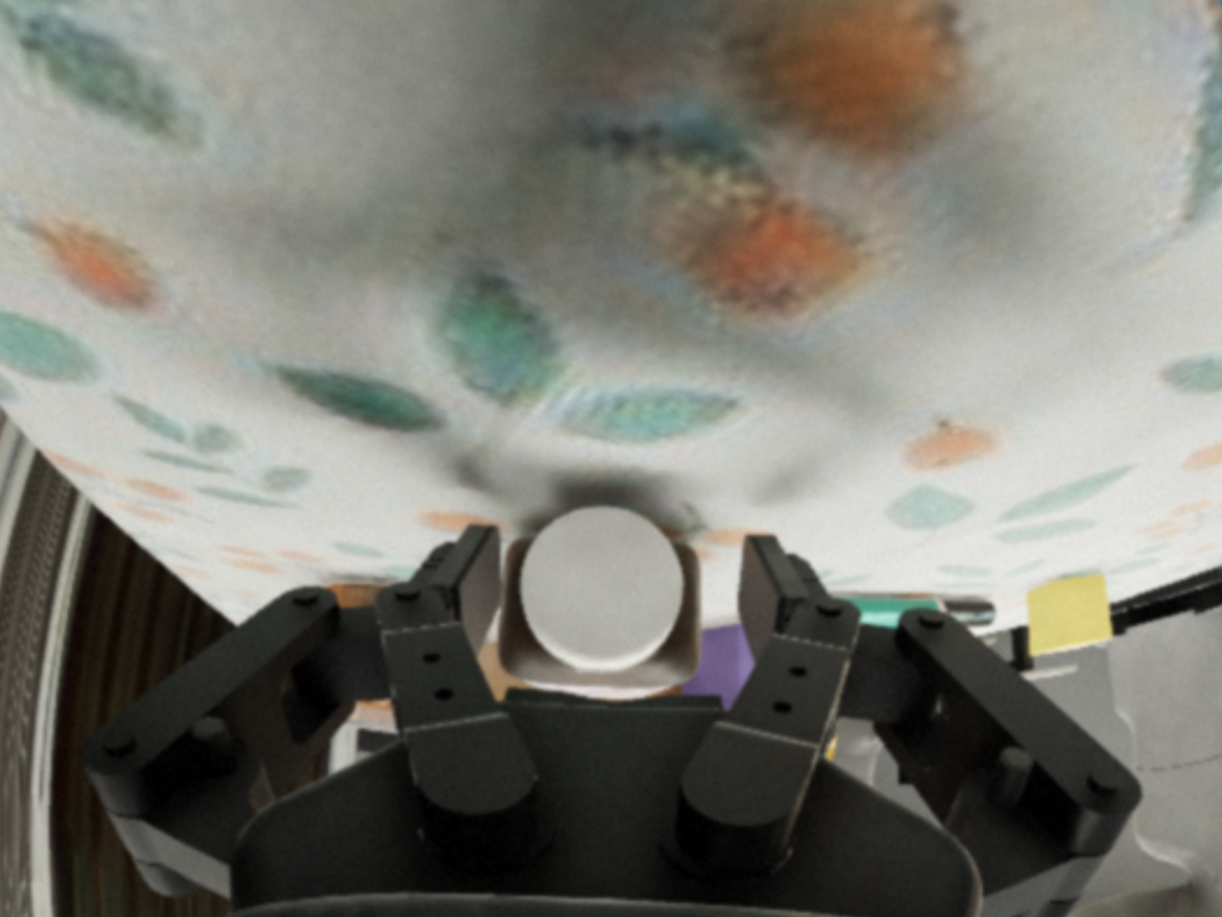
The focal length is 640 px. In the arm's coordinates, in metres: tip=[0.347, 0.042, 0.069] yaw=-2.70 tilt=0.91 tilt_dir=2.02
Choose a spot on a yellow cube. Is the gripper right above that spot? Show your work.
Yellow cube: pixel (1069, 601)
Where the gripper would land: (621, 530)
Error right in the picture ≈ 0.224 m
Error up in the picture ≈ -0.115 m
Picture right, in the arm's axes = (cos(yaw), sin(yaw)) = (cos(-2.70), sin(-2.70)) = (-0.904, -0.427)
Picture up, in the arm's axes = (-sin(yaw), cos(yaw)) = (0.427, -0.904)
Move = error right * picture right + error up * picture up = 0.224 * (-0.904, -0.427) + (-0.115) * (0.427, -0.904) = (-0.252, 0.008) m
Target = tip + move = (0.347, 0.042) + (-0.252, 0.008) = (0.095, 0.050) m
Distance to move = sqrt((-0.252)^2 + 0.008^2) = 0.252 m
Lined up (within 0.02 m)? 0.252 >= 0.02, so no
